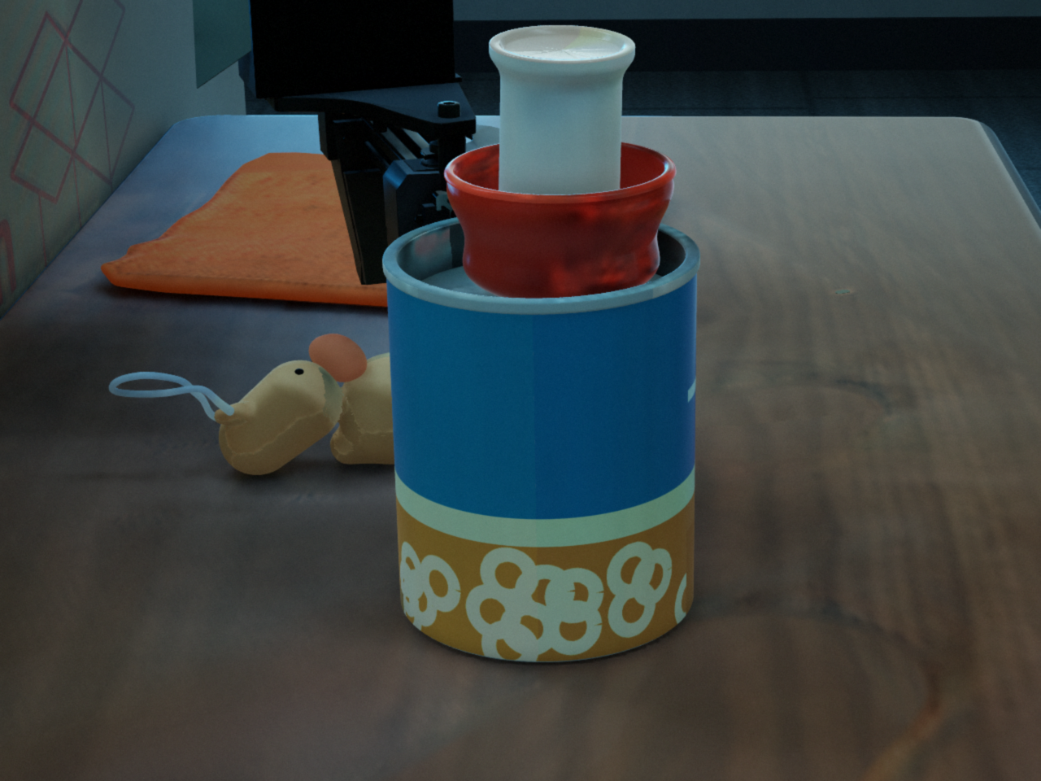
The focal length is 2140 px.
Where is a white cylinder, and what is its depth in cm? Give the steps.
Location: (548, 91)
Opposite edges: (500, 109), (622, 109)
Size in pixels = 622 - 500 = 122 px
Actual size ≈ 2.4 cm
Distance from the camera = focal length * actual size / size in pixels = 2140 * 2.4 / 122 = 42.1 cm
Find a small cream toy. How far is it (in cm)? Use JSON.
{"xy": [269, 434], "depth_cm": 52.6}
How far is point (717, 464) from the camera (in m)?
0.537
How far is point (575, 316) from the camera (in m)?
0.413
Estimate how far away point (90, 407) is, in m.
0.582
